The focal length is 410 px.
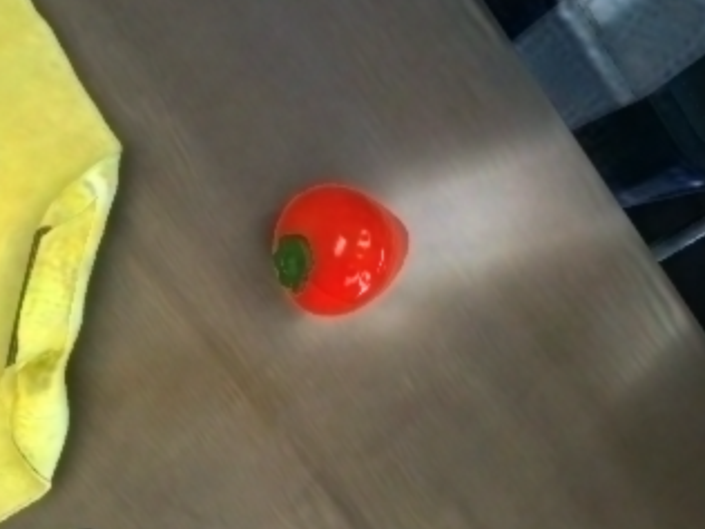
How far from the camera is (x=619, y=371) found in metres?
0.196

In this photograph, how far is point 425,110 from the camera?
178mm

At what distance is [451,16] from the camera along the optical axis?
0.610 feet

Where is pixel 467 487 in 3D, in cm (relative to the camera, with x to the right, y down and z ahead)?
(3.6, 8.5, 16.9)

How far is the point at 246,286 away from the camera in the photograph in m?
0.146

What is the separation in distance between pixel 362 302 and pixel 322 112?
0.255 ft

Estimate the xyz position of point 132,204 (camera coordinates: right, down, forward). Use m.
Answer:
(-0.082, -0.022, 0.134)

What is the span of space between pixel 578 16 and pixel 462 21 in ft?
0.115

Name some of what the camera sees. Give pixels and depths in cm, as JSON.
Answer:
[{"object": "red toy strawberry", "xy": [349, 246], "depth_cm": 11.9}]

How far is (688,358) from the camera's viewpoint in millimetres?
207

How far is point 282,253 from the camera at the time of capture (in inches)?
5.07

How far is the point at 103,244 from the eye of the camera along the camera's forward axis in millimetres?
128

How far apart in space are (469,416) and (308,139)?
11.9 centimetres

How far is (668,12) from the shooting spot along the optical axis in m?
0.182

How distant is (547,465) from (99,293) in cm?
17.9
